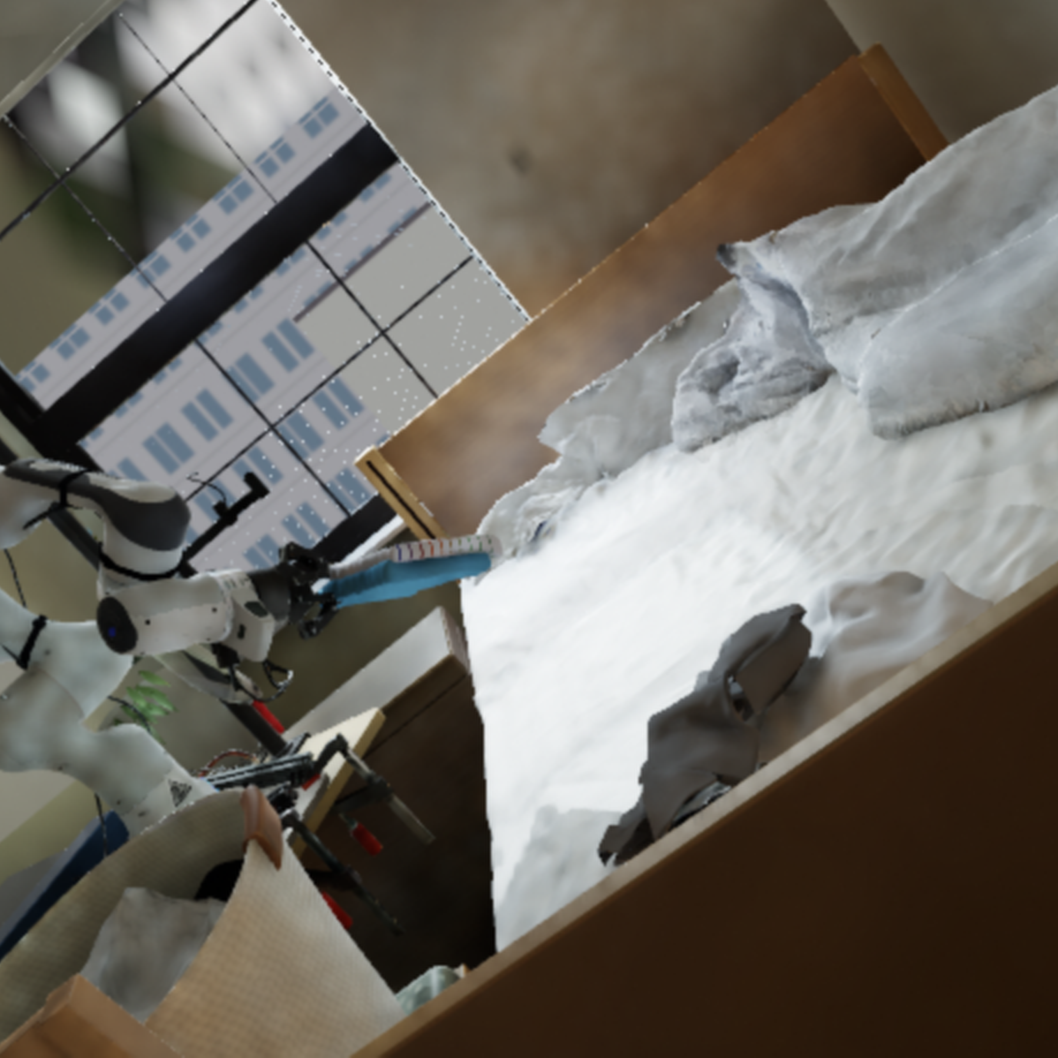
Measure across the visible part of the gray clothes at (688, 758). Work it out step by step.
Real span ≈ 32.6 cm
Edge pixels: (597, 853), (811, 632)
Span in pixels = √((811 − 597)² + (853 − 632)²) = 308 px
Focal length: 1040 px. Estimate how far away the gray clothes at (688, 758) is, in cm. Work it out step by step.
Depth = focal length × real span / span in pixels = 1040 × 32.6 / 308 = 110.1 cm
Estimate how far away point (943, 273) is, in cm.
152.4
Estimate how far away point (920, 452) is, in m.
1.402
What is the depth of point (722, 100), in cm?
245.7
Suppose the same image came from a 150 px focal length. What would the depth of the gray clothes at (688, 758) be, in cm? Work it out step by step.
Depth = focal length × real span / span in pixels = 150 × 32.6 / 308 = 15.9 cm
